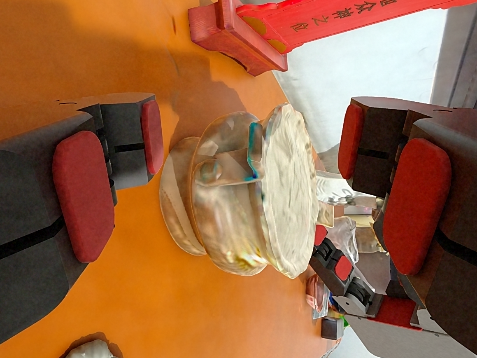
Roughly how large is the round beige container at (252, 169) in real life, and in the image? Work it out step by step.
Physical span: about 13.5 cm
Edge pixels: (216, 118), (266, 265)
Span in the image = sqrt((266 - 216)^2 + (265 - 118)^2) = 155 px
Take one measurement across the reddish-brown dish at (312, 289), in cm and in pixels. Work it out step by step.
Physical span: about 8.3 cm
Edge pixels: (315, 273), (315, 309)
Span in the image = 309 - 273 = 36 px
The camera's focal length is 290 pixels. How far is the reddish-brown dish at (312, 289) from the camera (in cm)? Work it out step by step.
Distance from the camera = focal length * physical span / span in the image = 290 * 8.3 / 36 = 66.9 cm
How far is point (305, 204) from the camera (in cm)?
28.5
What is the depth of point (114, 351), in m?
0.22
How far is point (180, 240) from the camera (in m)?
0.28
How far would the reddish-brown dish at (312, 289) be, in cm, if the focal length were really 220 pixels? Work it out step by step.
Distance from the camera = focal length * physical span / span in the image = 220 * 8.3 / 36 = 50.7 cm
